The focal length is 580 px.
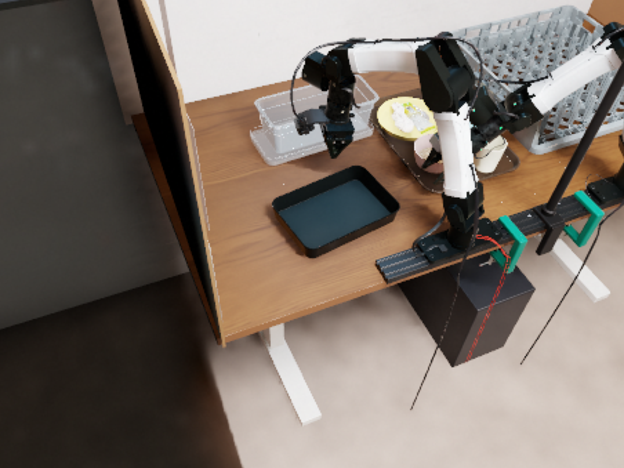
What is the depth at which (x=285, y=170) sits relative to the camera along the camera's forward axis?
60.25 inches

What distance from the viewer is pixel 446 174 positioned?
1.23 metres

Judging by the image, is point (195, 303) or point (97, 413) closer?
point (97, 413)

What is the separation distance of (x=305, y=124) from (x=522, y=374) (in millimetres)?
1229

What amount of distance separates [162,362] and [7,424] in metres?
0.51

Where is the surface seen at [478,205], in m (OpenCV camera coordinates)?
(0.353, -0.061, 1.234)

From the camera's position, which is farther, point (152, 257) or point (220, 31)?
point (152, 257)

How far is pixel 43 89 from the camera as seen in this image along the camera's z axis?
1.51 m

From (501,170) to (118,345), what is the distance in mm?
1394

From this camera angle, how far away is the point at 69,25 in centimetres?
142.9

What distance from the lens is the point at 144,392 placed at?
190.7 centimetres

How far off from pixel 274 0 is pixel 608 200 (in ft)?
3.31

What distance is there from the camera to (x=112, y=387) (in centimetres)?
191.7

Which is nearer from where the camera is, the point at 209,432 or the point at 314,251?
the point at 314,251

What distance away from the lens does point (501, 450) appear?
1.81 meters

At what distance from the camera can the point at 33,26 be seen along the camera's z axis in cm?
139.8

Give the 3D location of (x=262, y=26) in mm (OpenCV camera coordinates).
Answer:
(-135, -570, 1638)
